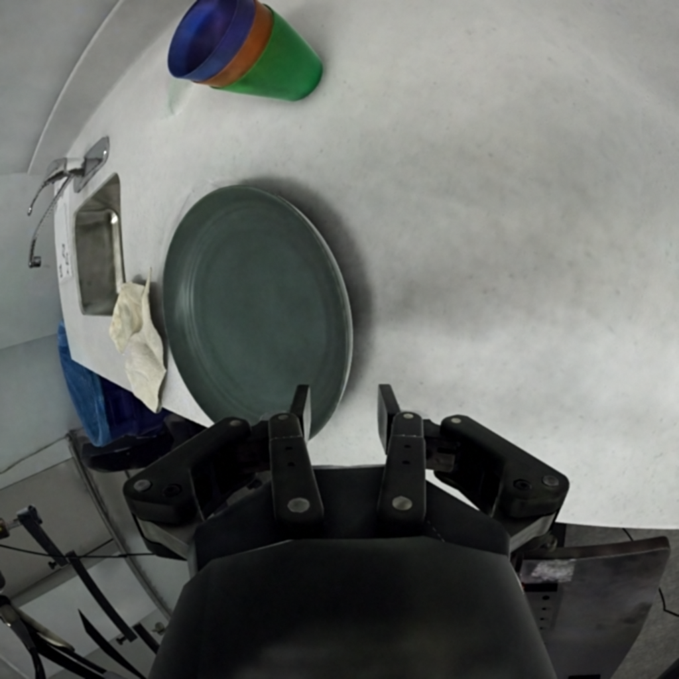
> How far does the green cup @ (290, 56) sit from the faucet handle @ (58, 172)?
about 60.1cm
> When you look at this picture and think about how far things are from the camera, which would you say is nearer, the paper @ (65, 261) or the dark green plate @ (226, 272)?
the dark green plate
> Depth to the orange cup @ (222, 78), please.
about 16.6cm
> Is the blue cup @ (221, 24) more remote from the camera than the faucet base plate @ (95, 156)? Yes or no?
no
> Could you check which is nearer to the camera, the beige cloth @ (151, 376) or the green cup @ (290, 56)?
the green cup
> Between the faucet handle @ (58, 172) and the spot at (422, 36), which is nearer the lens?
the spot at (422, 36)
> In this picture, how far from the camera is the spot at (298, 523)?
about 6.9cm
